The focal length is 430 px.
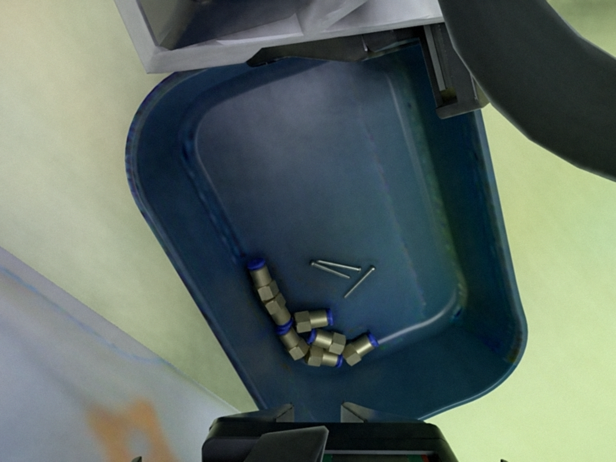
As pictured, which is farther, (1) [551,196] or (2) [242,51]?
(1) [551,196]

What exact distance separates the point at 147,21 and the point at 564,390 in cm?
43.2

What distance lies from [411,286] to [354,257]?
0.168 ft

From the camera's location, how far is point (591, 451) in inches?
16.18

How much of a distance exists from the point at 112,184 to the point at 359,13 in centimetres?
22.5

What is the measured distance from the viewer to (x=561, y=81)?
3.9 centimetres

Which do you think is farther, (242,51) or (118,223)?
(118,223)

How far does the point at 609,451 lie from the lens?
413 mm

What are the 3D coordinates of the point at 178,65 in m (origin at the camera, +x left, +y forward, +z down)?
(0.028, 0.093, -0.036)

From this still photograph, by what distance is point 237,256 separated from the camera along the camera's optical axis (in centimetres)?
29.4

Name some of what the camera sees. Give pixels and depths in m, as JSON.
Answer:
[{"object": "pipe connector", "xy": [261, 283], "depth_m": 0.292}]

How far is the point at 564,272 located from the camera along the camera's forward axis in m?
0.331

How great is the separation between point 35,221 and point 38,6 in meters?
0.127

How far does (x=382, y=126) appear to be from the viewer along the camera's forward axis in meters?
0.272

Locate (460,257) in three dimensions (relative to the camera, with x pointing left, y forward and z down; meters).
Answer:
(-0.106, 0.299, 0.018)

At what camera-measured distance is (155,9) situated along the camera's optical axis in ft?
0.229

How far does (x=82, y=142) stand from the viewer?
0.262 metres

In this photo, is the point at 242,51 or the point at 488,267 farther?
the point at 488,267
